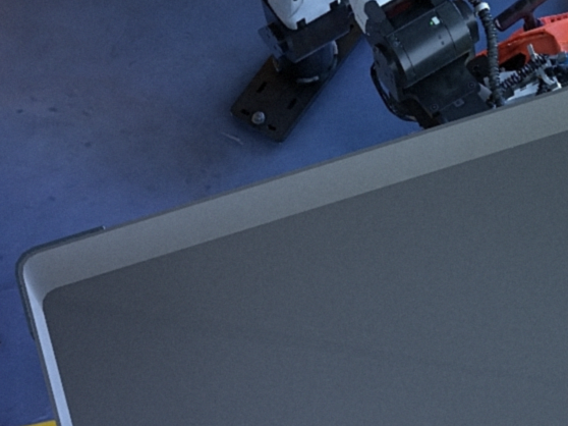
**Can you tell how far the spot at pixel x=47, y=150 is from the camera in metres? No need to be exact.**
1.9

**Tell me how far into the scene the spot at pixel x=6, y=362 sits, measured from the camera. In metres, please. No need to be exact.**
1.8

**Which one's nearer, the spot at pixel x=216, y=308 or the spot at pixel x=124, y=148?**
spot at pixel x=216, y=308

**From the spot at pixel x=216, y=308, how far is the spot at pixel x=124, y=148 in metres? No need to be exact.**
1.0

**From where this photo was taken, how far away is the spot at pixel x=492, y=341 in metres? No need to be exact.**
0.9

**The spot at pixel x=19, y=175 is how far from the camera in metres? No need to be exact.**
1.9

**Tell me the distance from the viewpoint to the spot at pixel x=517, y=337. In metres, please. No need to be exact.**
0.9

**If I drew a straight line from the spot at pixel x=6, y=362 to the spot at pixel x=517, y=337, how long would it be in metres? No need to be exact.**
1.0

